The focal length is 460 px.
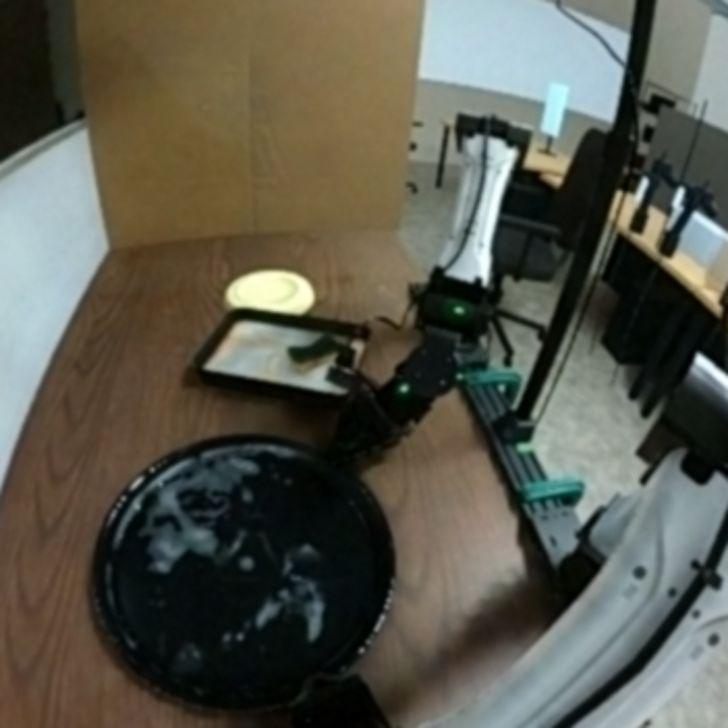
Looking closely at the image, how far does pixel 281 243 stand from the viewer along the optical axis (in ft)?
3.783

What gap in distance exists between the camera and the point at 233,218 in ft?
3.815

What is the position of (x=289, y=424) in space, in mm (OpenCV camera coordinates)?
(-109, 87, 659)

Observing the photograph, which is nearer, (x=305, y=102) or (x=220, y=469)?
(x=220, y=469)

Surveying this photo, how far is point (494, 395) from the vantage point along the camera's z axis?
2.373ft

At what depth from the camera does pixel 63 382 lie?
696 mm

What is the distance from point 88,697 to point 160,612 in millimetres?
133

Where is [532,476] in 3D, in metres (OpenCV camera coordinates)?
(0.236, 0.150, 0.596)

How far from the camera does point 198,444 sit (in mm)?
583

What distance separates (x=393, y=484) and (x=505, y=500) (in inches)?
6.16

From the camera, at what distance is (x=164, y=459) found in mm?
558

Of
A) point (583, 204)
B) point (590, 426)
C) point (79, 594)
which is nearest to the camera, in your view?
point (79, 594)

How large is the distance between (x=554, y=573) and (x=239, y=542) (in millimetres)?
380

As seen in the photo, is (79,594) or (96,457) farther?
(96,457)

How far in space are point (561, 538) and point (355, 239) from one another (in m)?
0.925

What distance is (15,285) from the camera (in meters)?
0.619

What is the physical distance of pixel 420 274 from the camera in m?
1.069
